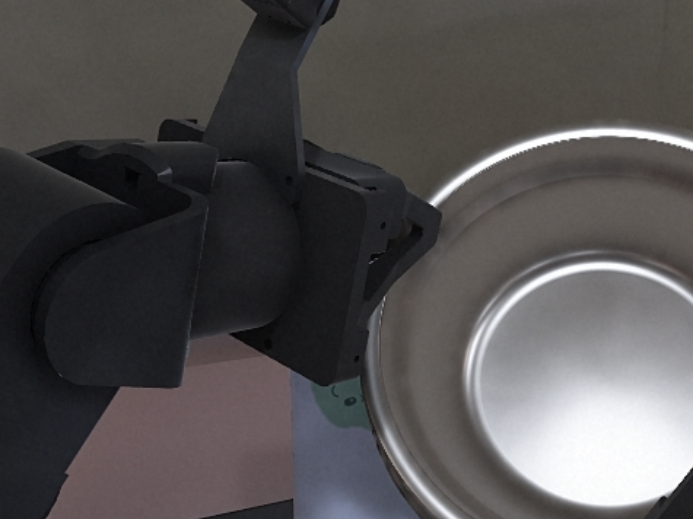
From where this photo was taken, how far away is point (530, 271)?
47.7 cm from the camera.
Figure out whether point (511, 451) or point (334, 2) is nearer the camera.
Should be point (334, 2).
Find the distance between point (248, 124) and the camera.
Roughly 35.2 cm.
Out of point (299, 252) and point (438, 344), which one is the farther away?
I think point (438, 344).
